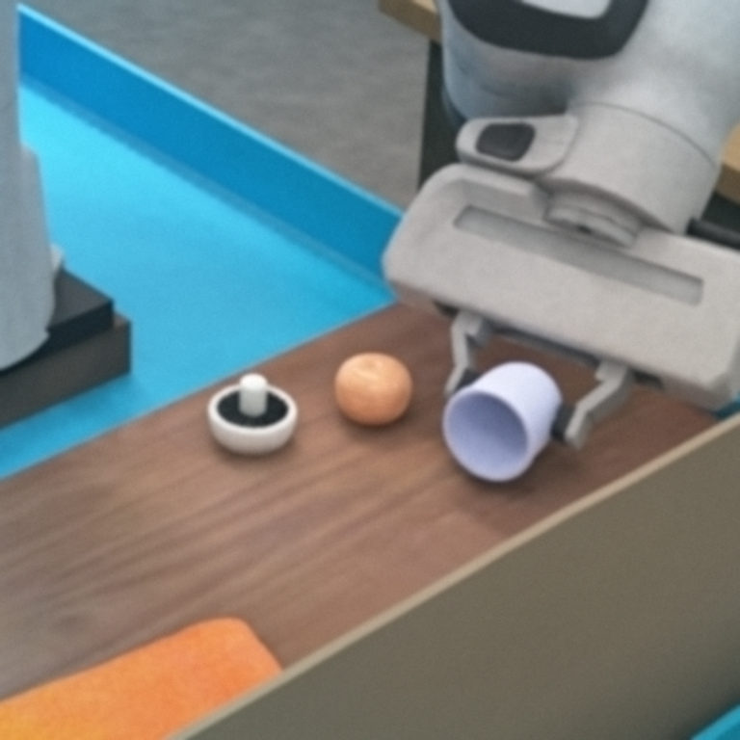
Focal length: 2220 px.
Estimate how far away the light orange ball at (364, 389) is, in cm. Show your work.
Physical span ≈ 3.9 cm
Endpoints: (336, 389), (410, 389)
Apparent span = 410 - 336 = 74 px
Distance = focal length · physical span / apparent span = 2220 · 3.9 / 74 = 117.0 cm
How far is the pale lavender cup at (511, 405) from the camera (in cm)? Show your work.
Physical span ≈ 6.2 cm
Endpoints: (463, 464), (540, 370)
Apparent span = √((540 - 463)² + (464 - 370)²) = 122 px
Distance = focal length · physical span / apparent span = 2220 · 6.2 / 122 = 112.8 cm
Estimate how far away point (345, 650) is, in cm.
78.2
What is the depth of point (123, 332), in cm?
127.7
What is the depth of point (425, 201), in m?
1.188
